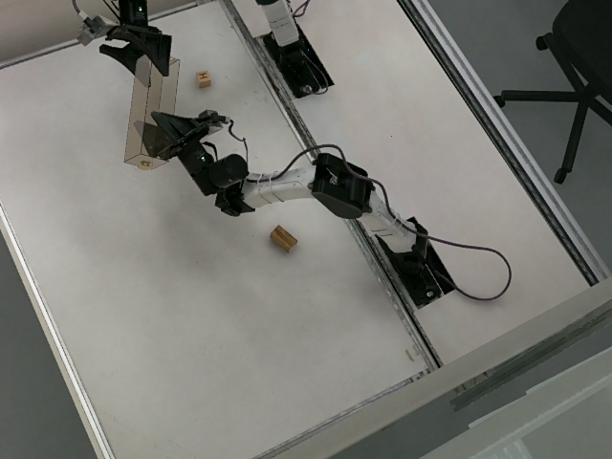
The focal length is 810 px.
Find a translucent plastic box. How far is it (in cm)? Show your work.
Position in the image: (152, 148)
Endpoints: (145, 170), (156, 67)
Apparent size = √((156 - 145)² + (170 - 67)²) = 104 px
Actual size ≈ 20.5 cm
Distance = focal length · actual size / apparent size = 810 · 20.5 / 104 = 159.7 cm
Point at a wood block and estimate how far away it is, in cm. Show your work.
Position in the image: (277, 233)
Endpoints: (273, 230), (293, 247)
Apparent size = √((293 - 273)² + (247 - 230)²) = 26 px
Actual size ≈ 6.1 cm
Distance = focal length · actual size / apparent size = 810 · 6.1 / 26 = 190.0 cm
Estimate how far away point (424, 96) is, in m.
2.135
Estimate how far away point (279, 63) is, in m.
2.078
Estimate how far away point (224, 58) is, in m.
2.081
